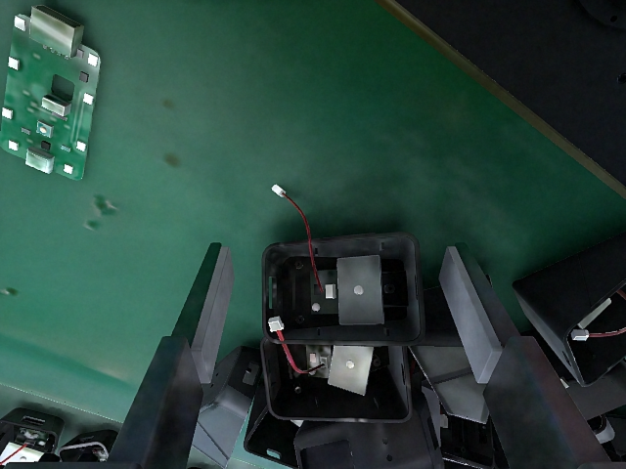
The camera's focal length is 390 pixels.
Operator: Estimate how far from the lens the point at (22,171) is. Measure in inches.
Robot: 6.3in
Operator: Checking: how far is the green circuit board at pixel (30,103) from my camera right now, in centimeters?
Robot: 14.3cm
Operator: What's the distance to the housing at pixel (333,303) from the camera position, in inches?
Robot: 6.6in
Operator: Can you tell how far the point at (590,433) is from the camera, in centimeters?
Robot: 8.7cm
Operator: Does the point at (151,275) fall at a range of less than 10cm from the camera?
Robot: Nope
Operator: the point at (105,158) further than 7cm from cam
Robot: Yep
